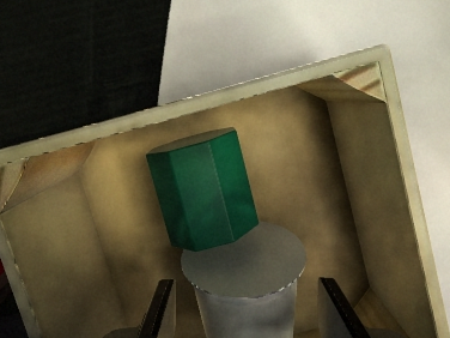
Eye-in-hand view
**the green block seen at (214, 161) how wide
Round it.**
4 centimeters

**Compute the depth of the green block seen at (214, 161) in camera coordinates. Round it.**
12 centimeters

